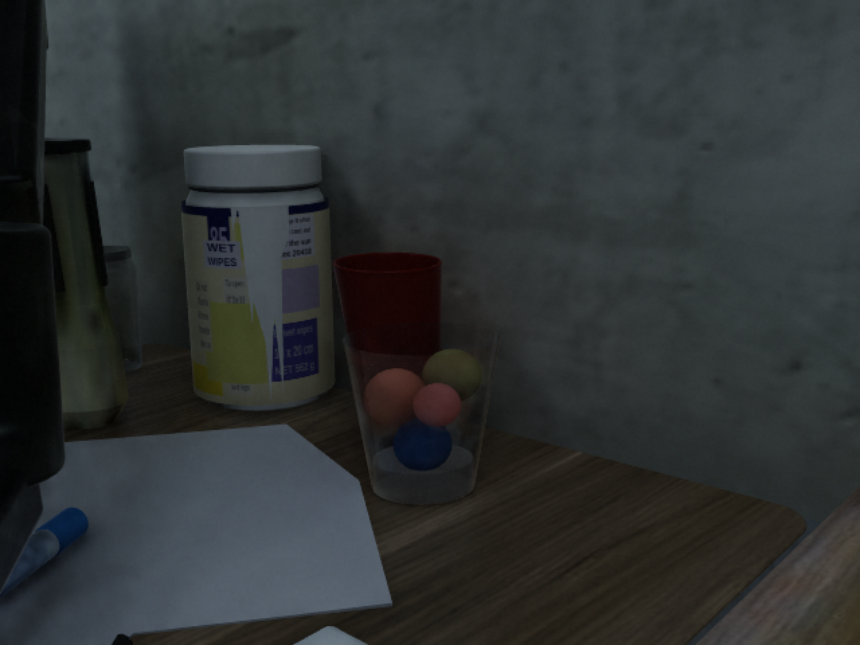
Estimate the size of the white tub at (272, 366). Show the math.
Real size ≈ 20.6 cm
Opposite edges: (251, 145), (265, 411)
Size in the image = √((265 - 251)² + (411 - 145)²) = 266 px
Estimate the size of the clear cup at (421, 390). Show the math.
Real size ≈ 12.0 cm
Opposite edges: (421, 322), (421, 504)
Size in the image = 504 - 322 = 182 px
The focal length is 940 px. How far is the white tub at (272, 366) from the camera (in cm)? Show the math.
Depth = focal length × real size / size in the image = 940 × 20.6 / 266 = 72.8 cm
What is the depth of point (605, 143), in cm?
60.5
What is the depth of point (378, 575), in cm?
48.5
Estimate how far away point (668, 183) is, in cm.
58.1
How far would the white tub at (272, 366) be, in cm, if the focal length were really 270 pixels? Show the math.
Depth = focal length × real size / size in the image = 270 × 20.6 / 266 = 20.9 cm
